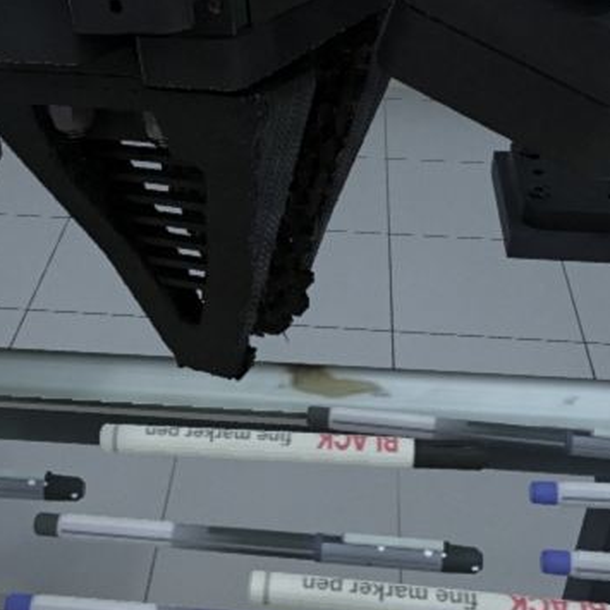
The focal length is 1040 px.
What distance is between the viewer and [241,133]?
0.17 metres

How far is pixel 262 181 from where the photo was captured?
7.29 inches

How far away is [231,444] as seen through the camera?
1.164 ft

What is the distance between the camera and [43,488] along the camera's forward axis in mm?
336

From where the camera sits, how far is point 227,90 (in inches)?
6.54

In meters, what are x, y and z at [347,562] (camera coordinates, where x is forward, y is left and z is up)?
(0.319, -0.013, -0.079)

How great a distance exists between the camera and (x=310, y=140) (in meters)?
0.22

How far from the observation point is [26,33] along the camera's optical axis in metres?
0.17

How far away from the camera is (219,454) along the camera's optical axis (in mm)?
356

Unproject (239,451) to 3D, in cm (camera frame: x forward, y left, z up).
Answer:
(35.5, 2.3, -5.0)
